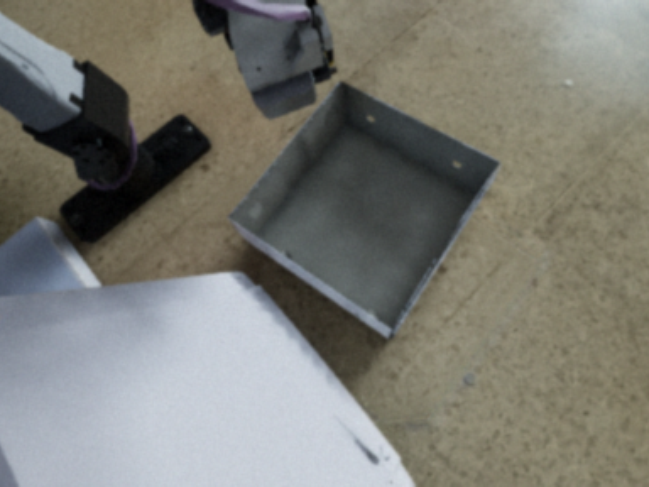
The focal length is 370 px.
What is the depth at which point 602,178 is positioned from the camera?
427 mm

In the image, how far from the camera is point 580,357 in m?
0.369

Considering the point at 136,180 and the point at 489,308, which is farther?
the point at 136,180

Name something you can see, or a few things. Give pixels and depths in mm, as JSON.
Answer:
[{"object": "open box", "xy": [342, 215], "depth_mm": 447}]

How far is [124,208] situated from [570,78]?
0.598 metres

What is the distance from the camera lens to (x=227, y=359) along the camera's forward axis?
278 millimetres

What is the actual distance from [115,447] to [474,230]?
38.2 centimetres

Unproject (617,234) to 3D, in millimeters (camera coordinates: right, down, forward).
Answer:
(329, -10, 404)

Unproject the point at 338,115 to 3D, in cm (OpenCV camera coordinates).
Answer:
(1.9, -15.7, 45.8)

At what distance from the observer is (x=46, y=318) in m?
0.214

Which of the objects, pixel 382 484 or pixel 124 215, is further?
pixel 124 215

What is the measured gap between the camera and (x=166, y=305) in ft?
0.921

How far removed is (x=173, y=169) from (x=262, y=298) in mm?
230

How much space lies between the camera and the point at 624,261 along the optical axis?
394 millimetres

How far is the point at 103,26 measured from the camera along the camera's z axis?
23.66 inches

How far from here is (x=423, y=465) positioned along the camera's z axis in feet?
1.167

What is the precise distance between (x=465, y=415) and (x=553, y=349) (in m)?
0.114

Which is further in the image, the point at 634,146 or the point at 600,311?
the point at 634,146
